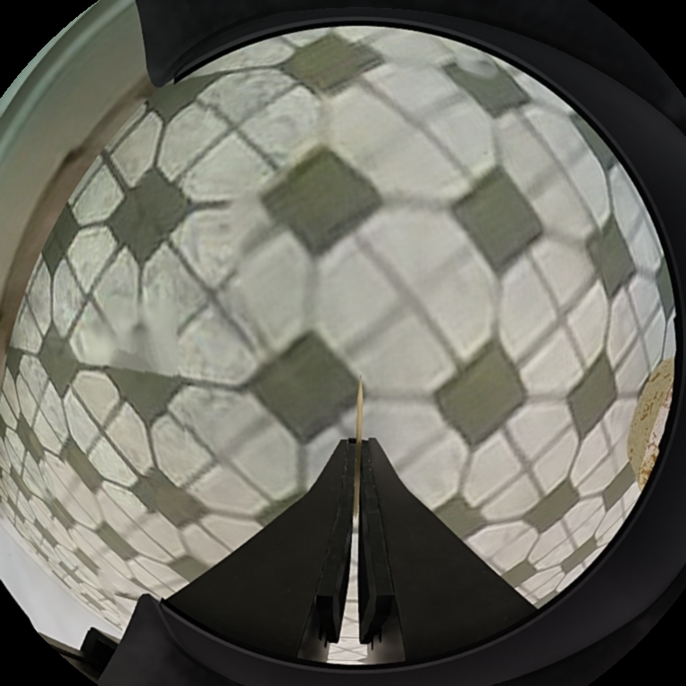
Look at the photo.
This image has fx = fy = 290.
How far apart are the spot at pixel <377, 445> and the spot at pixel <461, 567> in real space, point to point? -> Roughly 5.5 centimeters.
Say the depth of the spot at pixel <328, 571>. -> I'd say 3.5 centimeters.
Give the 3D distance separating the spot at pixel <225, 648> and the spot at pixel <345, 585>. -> Roughly 7.6 centimeters in a straight line.
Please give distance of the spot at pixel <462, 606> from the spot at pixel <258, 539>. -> About 3.4 centimeters, straight-line.
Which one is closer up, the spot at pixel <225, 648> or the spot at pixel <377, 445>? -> Pretty sure it's the spot at pixel <225, 648>.
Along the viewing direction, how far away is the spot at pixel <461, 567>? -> That's 3.3 centimeters.
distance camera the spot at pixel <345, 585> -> Around 6.2 centimeters.
